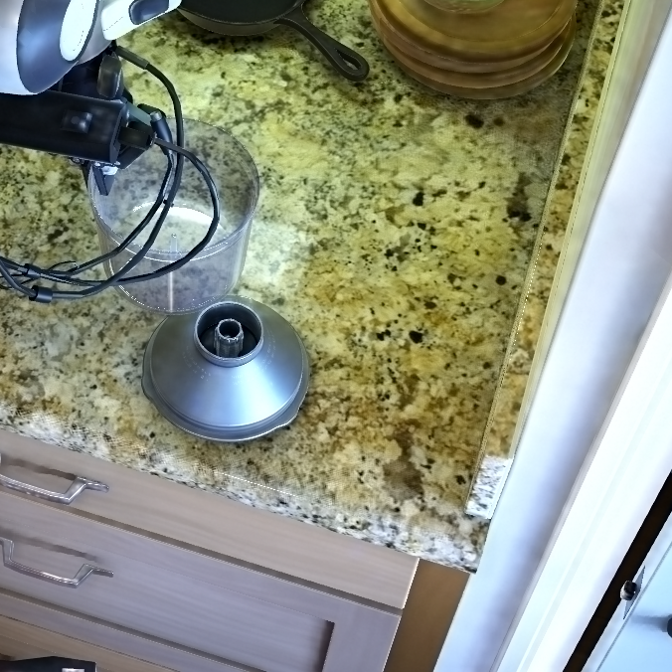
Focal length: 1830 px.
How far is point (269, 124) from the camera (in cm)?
168.4
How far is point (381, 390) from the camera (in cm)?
153.4
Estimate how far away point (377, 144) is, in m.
1.675
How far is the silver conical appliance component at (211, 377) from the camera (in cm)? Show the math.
True size ≈ 13.7 cm
Edges: (148, 399), (305, 345)
Apparent size = √((305 - 148)² + (399 - 345)²) = 166 px
Distance from the camera = focal length × true size / apparent size = 1830 × 13.7 / 166 = 151.0 cm
